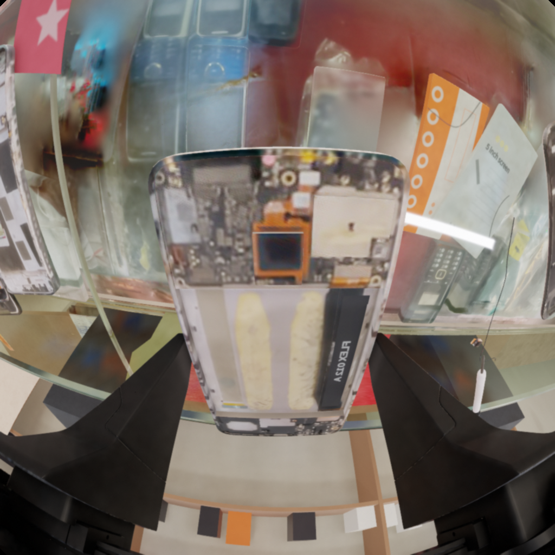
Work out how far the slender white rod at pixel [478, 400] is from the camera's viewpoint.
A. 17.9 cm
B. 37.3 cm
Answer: A
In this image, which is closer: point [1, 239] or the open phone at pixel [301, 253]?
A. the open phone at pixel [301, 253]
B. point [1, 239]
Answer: A
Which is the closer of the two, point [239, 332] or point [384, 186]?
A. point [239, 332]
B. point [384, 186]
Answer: B
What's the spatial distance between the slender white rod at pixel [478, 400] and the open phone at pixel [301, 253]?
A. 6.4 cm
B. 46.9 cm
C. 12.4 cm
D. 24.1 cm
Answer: D
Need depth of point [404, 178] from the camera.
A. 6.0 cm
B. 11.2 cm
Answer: A
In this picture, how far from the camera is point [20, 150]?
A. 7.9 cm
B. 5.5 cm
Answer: A
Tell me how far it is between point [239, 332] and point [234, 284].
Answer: 2.2 cm
